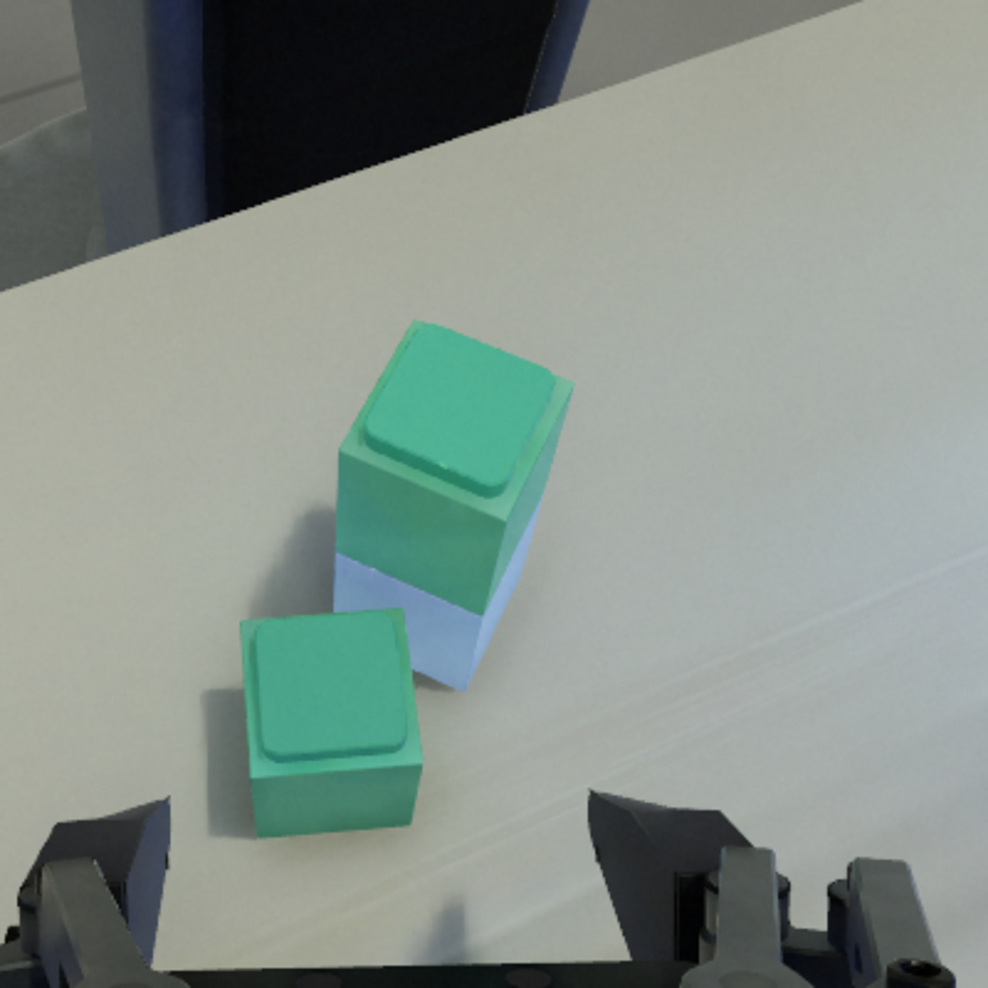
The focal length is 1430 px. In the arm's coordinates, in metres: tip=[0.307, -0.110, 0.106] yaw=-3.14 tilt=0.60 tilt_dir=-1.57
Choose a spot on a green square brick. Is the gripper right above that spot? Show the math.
Green square brick: pixel (329, 675)
Where the gripper would land: (363, 895)
Error right in the picture ~ -0.007 m
Error up in the picture ~ 0.030 m
Picture right, in the arm's axes = (cos(yaw), sin(yaw)) = (cos(-3.14), sin(-3.14)) = (-1.000, -0.002)
Picture up, in the arm's axes = (-sin(yaw), cos(yaw)) = (0.002, -1.000)
Move = error right * picture right + error up * picture up = -0.007 * (-1.000, -0.002) + 0.030 * (0.002, -1.000) = (0.007, -0.030) m
Goal = tip + move = (0.307, -0.110) + (0.007, -0.030) = (0.314, -0.140) m
Distance to move = sqrt(0.007**2 + (-0.030)**2) = 0.031 m
Lined up (within 0.02 m)? 0.031 >= 0.02, so no
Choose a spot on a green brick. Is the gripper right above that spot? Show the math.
Green brick: pixel (485, 477)
Where the gripper would land: (363, 895)
Error right in the picture ~ 0.019 m
Error up in the picture ~ 0.049 m
Picture right, in the arm's axes = (cos(yaw), sin(yaw)) = (cos(-3.14), sin(-3.14)) = (-1.000, -0.002)
Picture up, in the arm's axes = (-sin(yaw), cos(yaw)) = (0.002, -1.000)
Move = error right * picture right + error up * picture up = 0.019 * (-1.000, -0.002) + 0.049 * (0.002, -1.000) = (-0.019, -0.049) m
Goal = tip + move = (0.307, -0.110) + (-0.019, -0.049) = (0.288, -0.159) m
Distance to move = sqrt((-0.019)**2 + (-0.049)**2) = 0.053 m
Lined up (within 0.02 m)? 0.053 >= 0.02, so no
